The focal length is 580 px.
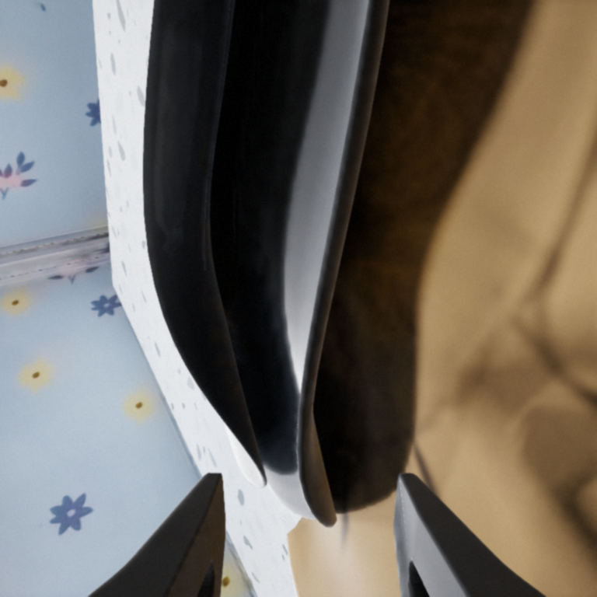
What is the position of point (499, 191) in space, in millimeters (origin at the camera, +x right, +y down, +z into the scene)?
(40, -21, 114)

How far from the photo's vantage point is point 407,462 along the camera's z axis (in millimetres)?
157

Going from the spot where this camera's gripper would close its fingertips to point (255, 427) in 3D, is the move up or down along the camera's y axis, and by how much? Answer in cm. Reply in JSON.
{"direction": "down", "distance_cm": 3.0}

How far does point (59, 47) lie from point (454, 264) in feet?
2.050

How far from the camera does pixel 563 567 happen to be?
0.110 m

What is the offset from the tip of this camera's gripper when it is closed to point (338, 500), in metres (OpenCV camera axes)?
(0.013, 0.037, 0.105)

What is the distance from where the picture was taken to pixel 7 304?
28.25 inches

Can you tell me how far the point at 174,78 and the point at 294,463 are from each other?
0.161 metres

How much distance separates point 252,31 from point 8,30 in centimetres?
49.8

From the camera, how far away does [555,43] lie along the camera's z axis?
10.9 cm

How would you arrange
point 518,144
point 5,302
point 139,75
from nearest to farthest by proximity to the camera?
point 518,144, point 139,75, point 5,302

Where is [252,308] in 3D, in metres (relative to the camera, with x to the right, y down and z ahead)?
(-0.018, 0.004, 0.224)

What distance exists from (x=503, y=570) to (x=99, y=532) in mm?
546

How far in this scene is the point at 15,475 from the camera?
56.9 cm

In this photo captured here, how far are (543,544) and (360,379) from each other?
0.230ft

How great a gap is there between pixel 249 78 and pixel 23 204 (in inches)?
23.92

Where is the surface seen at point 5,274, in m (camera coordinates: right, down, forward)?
(-0.374, -0.031, 0.737)

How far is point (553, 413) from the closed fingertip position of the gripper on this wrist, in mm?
49

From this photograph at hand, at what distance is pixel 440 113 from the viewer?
0.416 feet

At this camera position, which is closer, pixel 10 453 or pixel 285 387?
pixel 285 387

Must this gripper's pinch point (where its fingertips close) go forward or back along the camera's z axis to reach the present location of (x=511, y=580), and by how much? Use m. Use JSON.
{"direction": "back", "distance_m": 0.039}

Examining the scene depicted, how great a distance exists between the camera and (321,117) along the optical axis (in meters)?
0.145

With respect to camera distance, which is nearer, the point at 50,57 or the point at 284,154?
the point at 284,154

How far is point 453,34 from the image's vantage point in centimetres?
13.1

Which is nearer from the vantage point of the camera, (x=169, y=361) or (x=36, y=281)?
(x=169, y=361)

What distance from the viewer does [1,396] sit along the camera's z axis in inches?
24.71

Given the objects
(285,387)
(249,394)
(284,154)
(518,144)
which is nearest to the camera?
(518,144)
